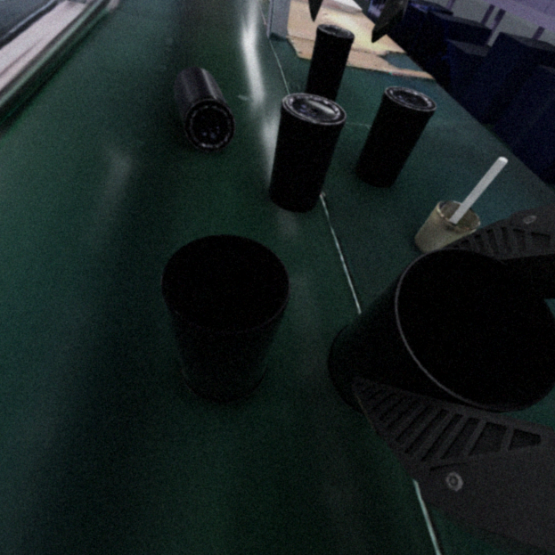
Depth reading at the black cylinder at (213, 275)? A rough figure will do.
About 18cm
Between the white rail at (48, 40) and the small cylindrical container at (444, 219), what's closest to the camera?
The small cylindrical container
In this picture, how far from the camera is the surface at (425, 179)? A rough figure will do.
About 44cm
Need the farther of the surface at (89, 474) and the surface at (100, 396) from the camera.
The surface at (100, 396)
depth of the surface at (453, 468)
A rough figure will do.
About 8cm
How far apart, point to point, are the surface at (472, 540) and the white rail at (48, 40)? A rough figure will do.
About 82cm
